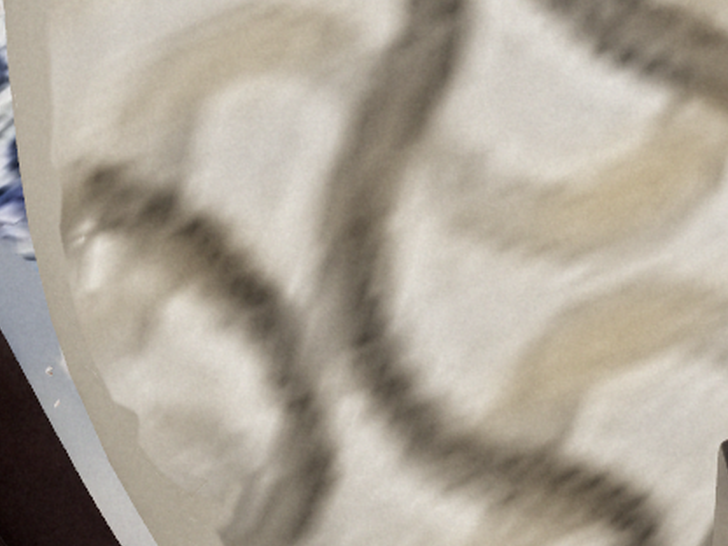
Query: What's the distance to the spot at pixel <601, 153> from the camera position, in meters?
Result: 0.462 meters.
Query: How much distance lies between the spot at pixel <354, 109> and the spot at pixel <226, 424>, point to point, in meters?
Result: 0.097 meters.
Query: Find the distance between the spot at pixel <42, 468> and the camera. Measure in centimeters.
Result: 85.0 centimeters.
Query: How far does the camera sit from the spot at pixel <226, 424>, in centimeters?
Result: 52.6 centimeters.
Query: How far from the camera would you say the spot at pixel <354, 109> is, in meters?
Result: 0.488 meters.
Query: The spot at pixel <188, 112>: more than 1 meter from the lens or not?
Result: No.
